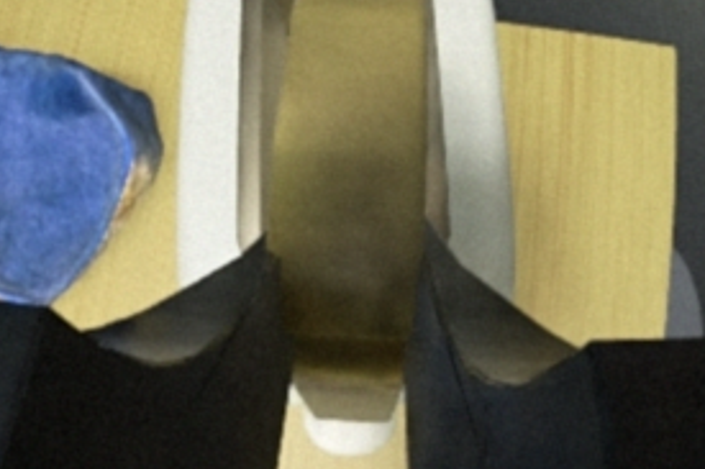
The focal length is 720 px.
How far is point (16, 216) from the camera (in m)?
0.444
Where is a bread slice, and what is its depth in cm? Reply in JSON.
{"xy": [355, 144], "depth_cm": 11.4}
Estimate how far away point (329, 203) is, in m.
0.112
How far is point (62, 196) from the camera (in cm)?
43.7
